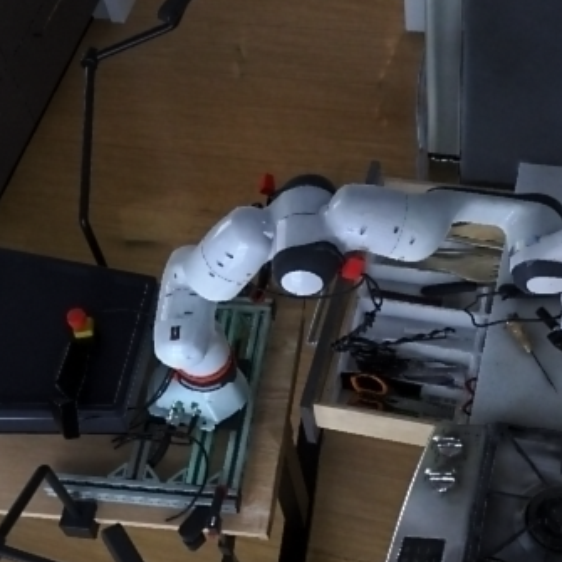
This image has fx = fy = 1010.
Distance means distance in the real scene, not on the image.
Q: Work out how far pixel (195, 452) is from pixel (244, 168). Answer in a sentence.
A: Pixel (244, 168) lies at a distance from pixel (195, 452) of about 1.68 meters.
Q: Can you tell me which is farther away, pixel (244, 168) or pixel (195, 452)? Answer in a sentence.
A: From the camera's viewpoint, the farther of pixel (244, 168) and pixel (195, 452) is pixel (244, 168).
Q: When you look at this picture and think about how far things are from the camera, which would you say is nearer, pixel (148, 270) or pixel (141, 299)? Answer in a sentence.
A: Weighing pixel (148, 270) against pixel (141, 299) for camera distance, the nearer is pixel (141, 299).
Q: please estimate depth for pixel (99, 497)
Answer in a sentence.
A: From where the picture was taken, pixel (99, 497) is about 2.10 meters away.
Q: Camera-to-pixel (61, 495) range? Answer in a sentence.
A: In this image, the depth of pixel (61, 495) is roughly 1.98 meters.
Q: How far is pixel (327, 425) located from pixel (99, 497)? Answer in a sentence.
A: The vector from pixel (327, 425) to pixel (99, 497) has a length of 0.51 meters.
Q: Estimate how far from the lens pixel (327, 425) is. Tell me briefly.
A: Pixel (327, 425) sits 2.12 meters from the camera.
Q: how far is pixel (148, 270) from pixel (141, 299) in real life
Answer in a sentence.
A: The vector from pixel (141, 299) to pixel (148, 270) has a length of 1.23 meters.
